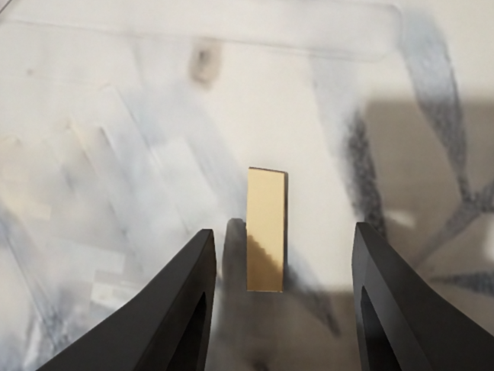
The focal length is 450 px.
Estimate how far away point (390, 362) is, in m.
0.092
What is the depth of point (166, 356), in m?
0.073
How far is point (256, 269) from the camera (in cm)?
12.4
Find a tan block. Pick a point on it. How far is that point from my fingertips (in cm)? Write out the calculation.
Where the fingertips would meet: pixel (283, 244), depth ≈ 11.3 cm
Tan block: pixel (265, 205), depth ≈ 12.3 cm
Ahead = object depth - fingertip depth = 12.3 - 11.3 = 1.0 cm
Right of the fingertips ≈ -0.5 cm
Down from the fingertips ≈ -0.8 cm
Total distance = sqrt(ahead^2 + right^2 + down^2) = sqrt(1.0^2 + (-0.5)^2 + (-0.8)^2) = 1.4 cm
